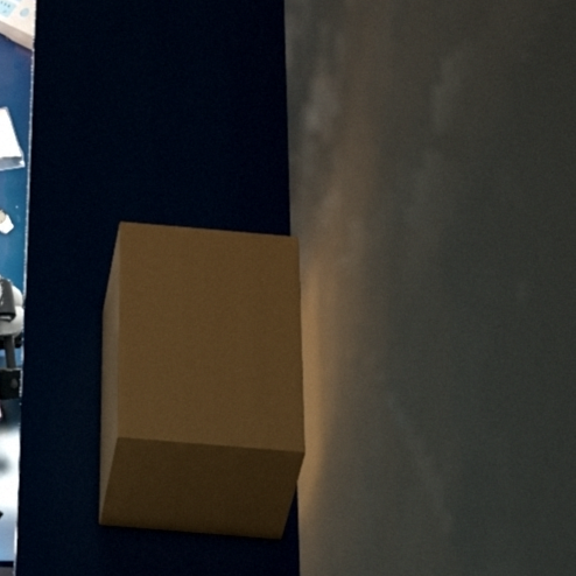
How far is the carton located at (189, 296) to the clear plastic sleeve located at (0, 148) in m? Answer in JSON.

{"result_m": 1.20}

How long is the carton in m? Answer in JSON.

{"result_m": 0.34}

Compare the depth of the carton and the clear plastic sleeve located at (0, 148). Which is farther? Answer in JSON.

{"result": "clear plastic sleeve"}

